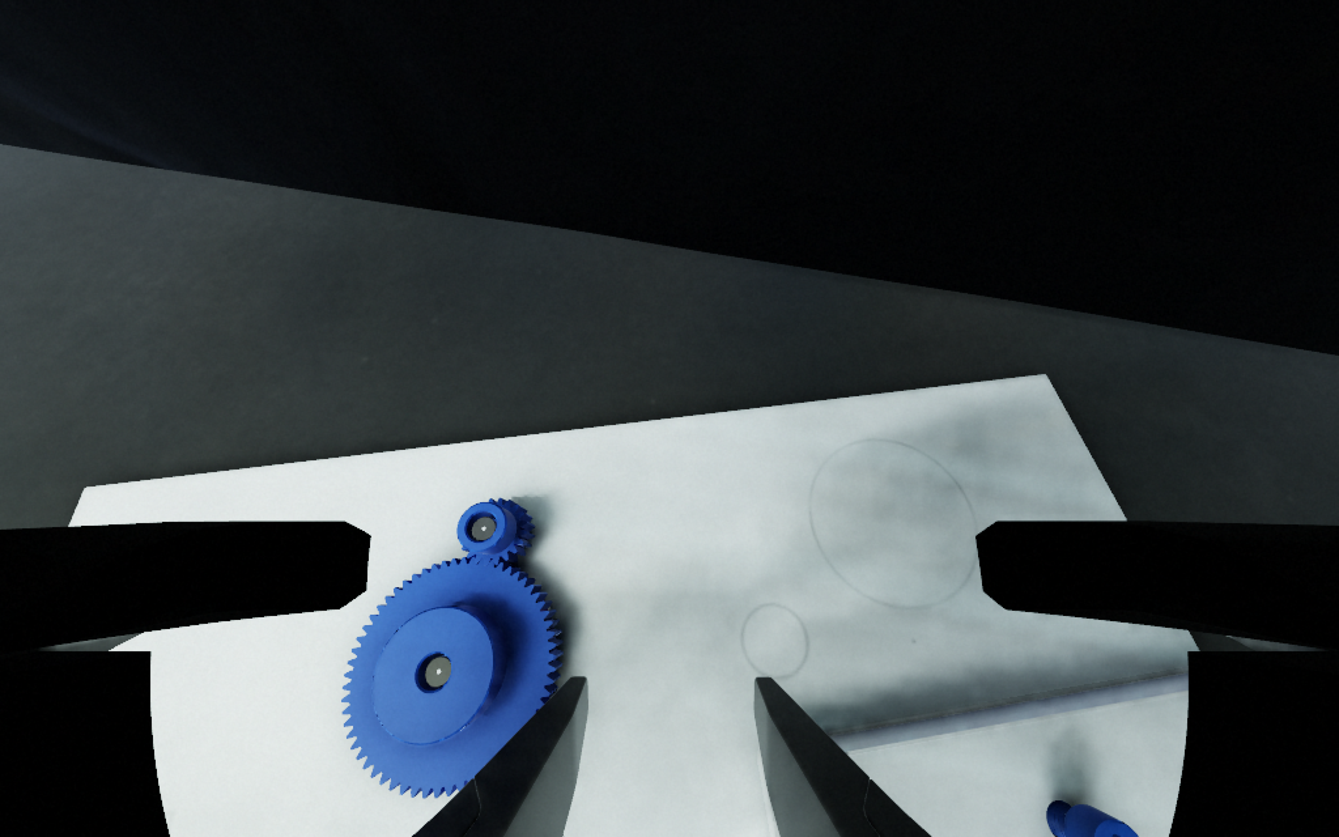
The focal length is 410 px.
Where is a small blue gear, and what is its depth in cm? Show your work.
Position in the image: (510, 535)
Edges: (457, 536), (534, 525)
Size in the image = √((534 − 457)² + (536 − 525)²) = 78 px
Actual size ≈ 2.5 cm
Depth = focal length × actual size / size in the image = 410 × 2.5 / 78 = 13.1 cm
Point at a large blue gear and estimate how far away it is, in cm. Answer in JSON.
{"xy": [498, 641], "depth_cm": 12.2}
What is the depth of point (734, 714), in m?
0.129
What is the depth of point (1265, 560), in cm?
1.3
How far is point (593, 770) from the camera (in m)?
0.123
